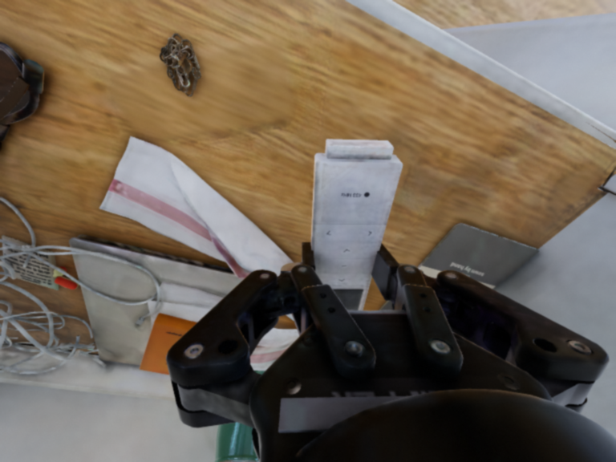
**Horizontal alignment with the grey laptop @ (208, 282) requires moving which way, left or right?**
left

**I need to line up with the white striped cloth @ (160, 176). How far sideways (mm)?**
left 164 millimetres

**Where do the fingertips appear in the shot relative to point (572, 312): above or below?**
above

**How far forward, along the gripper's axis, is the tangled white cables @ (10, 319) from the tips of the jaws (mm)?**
117 millimetres

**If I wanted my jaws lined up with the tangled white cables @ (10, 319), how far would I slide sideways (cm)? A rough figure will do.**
left 41 centimetres

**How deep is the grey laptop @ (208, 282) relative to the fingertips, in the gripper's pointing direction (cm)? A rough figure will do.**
13 centimetres

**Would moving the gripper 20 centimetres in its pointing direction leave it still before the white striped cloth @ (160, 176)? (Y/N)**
N

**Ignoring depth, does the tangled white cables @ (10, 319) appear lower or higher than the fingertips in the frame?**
lower

